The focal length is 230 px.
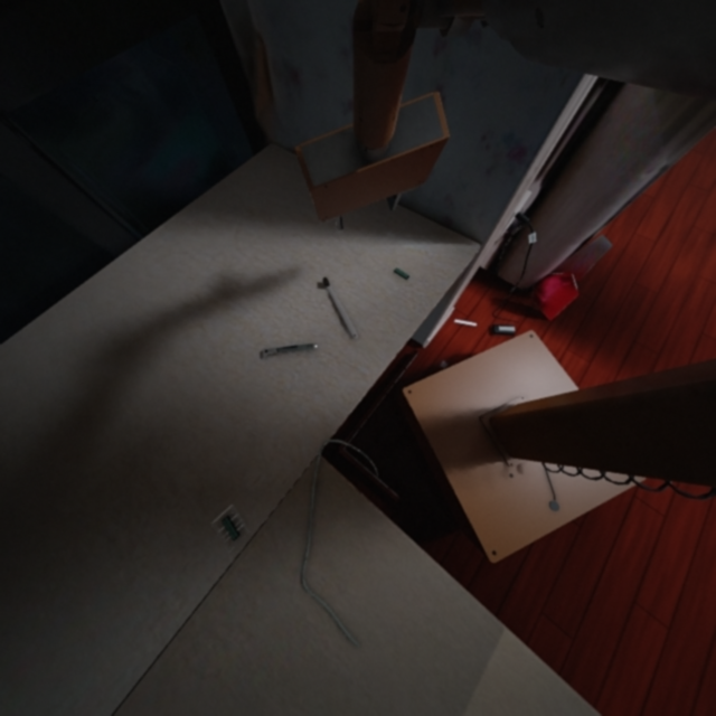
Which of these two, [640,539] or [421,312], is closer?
[421,312]

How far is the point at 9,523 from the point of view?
16.83 inches

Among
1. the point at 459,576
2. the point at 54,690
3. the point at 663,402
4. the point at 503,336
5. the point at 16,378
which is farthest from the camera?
the point at 503,336

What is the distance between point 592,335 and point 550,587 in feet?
3.585

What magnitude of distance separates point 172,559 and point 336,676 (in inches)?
12.35

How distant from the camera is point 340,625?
14.09 inches

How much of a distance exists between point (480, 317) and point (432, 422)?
0.702 meters

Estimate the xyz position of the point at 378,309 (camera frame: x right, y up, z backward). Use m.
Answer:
(0.047, 0.112, -0.536)

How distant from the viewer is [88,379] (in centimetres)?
51.2

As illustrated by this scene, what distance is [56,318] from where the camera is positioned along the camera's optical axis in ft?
1.862

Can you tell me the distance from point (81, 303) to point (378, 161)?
0.783 meters

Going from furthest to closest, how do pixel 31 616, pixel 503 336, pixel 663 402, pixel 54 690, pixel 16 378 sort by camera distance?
pixel 503 336, pixel 16 378, pixel 31 616, pixel 54 690, pixel 663 402

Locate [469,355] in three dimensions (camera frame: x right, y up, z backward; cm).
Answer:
(54.5, 1.4, -114.6)

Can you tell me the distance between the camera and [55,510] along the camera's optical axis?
1.413ft

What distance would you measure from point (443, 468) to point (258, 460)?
1.918ft

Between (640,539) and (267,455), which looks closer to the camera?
(267,455)

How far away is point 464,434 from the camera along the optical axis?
0.788 meters

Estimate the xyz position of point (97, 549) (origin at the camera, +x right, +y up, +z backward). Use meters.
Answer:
(-0.453, -0.334, -0.408)

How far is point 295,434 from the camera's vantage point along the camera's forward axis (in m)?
0.455

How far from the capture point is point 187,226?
0.646 m

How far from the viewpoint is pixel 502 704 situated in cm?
32.7

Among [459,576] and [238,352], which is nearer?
[238,352]

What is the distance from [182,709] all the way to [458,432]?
0.789 m
